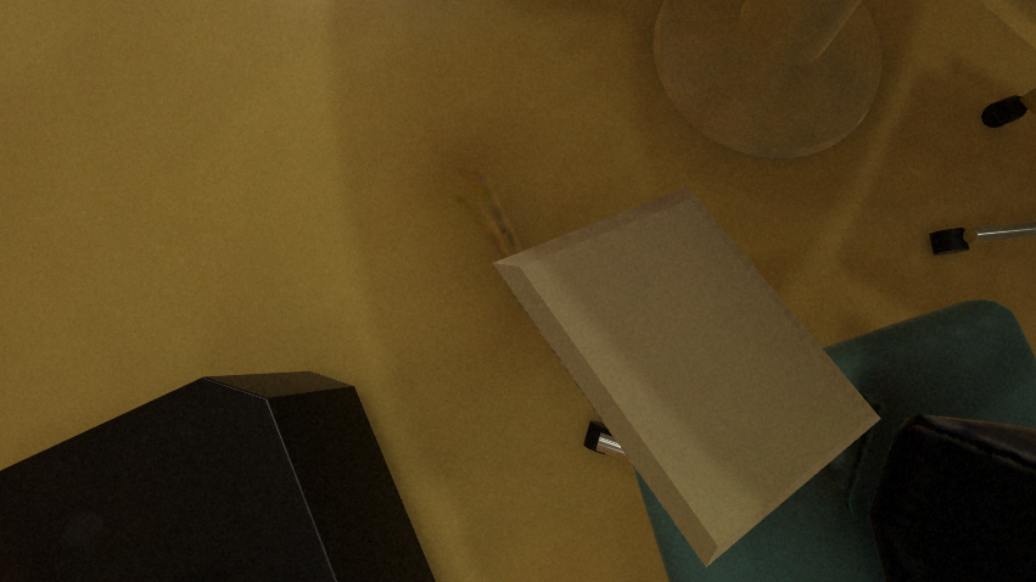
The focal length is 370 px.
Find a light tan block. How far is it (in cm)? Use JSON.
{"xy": [619, 329], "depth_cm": 15.0}
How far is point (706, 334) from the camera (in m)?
0.151
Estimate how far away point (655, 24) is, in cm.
86.8
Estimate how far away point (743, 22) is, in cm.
78.8
